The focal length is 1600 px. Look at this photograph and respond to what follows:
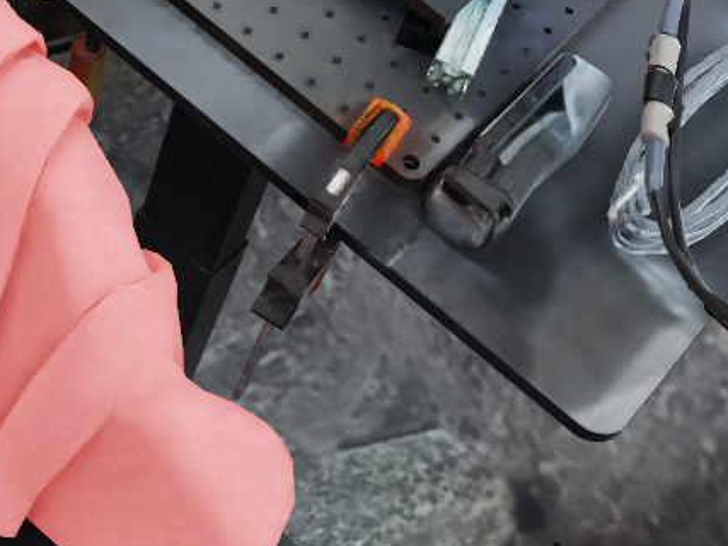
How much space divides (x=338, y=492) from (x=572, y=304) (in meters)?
0.775

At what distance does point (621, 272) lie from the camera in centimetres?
96.2

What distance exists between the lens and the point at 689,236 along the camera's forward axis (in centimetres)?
97.0

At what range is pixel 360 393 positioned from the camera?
5.706 ft

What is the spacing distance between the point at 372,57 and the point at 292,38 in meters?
0.051

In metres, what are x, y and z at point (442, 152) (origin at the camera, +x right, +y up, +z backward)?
(0.046, 0.071, -0.956)

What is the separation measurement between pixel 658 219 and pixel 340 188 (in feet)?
0.627

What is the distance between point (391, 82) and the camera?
97.3 cm

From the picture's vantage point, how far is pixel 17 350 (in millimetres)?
655

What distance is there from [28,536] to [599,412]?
0.352 metres

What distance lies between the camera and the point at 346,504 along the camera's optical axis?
5.474 ft

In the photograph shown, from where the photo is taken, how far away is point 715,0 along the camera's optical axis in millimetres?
1106

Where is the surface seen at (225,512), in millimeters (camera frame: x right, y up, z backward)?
(-54, -94, -632)

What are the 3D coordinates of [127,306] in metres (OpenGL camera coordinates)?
(-0.095, -0.014, -0.636)

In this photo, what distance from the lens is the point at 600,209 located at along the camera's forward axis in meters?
0.983

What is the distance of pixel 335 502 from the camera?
1665 mm
